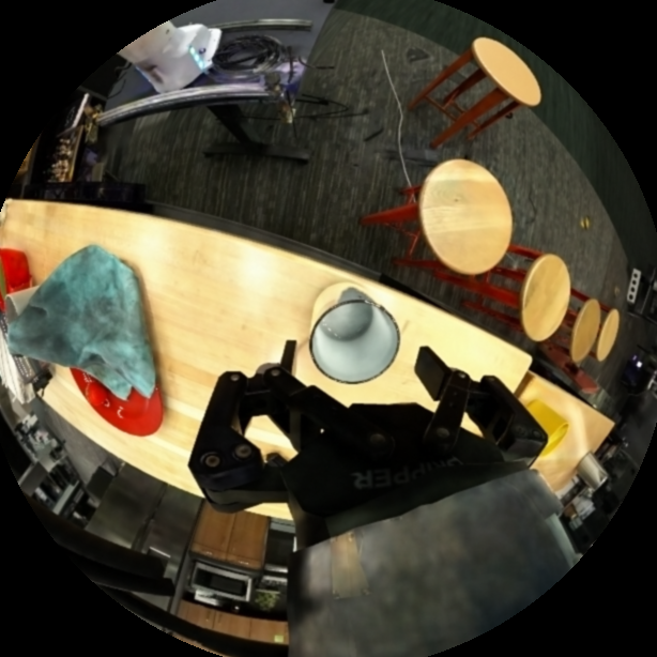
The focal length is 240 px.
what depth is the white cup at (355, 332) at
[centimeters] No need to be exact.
That's 27 centimeters.
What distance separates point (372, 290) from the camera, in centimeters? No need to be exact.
It's roughly 27 centimeters from the lens.
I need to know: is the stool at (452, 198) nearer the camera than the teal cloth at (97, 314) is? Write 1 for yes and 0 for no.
0
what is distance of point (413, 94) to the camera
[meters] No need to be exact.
0.83 meters, roughly.
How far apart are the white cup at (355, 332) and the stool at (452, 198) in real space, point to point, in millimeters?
About 505 millimeters.
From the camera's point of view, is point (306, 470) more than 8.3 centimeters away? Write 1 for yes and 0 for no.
0
